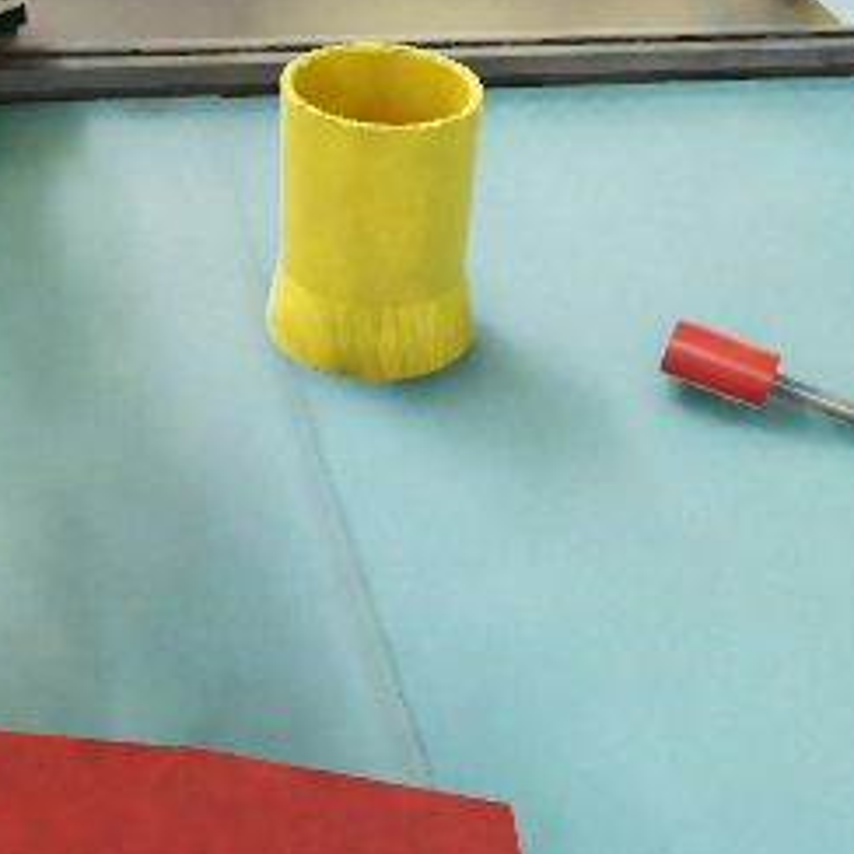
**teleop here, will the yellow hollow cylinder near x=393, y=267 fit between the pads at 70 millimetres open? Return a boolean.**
True

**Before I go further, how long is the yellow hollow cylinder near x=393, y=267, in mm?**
77

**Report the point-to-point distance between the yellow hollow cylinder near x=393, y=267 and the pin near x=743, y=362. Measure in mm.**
85

